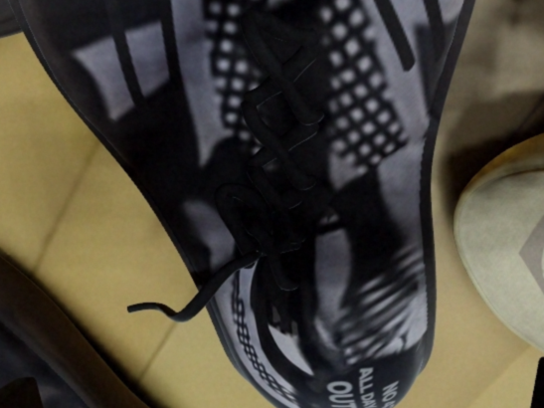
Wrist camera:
Query: Figure out the depth difference between the spot at pixel column 101, row 311 and the closer spot at pixel column 384, row 305
Options: 1.2 inches | 4.0 inches | 1.8 inches | 2.7 inches
Result: 4.0 inches
Query: Figure out the depth difference between the spot at pixel column 488, row 199 and the closer spot at pixel column 374, row 289
Options: 0.4 inches | 0.2 inches | 0.6 inches | 1.0 inches
Result: 1.0 inches
Query: Figure out the depth difference between the spot at pixel column 25, row 165 and the closer spot at pixel column 541, row 221
Options: 4.2 inches | 2.3 inches
Result: 2.3 inches
Query: Depth of the spot at pixel column 243, row 38 from the viewer?
Options: 5.2 inches | 1.8 inches | 3.1 inches
Result: 5.2 inches
Query: Please estimate how far the spot at pixel column 541, row 221 lies from the spot at pixel column 25, row 165.
Options: 12.5 inches | 7.4 inches
Result: 7.4 inches
Query: The spot at pixel column 488, row 199 and the spot at pixel column 384, row 305: distance?
Options: 3.0 inches | 4.6 inches | 2.0 inches
Result: 2.0 inches
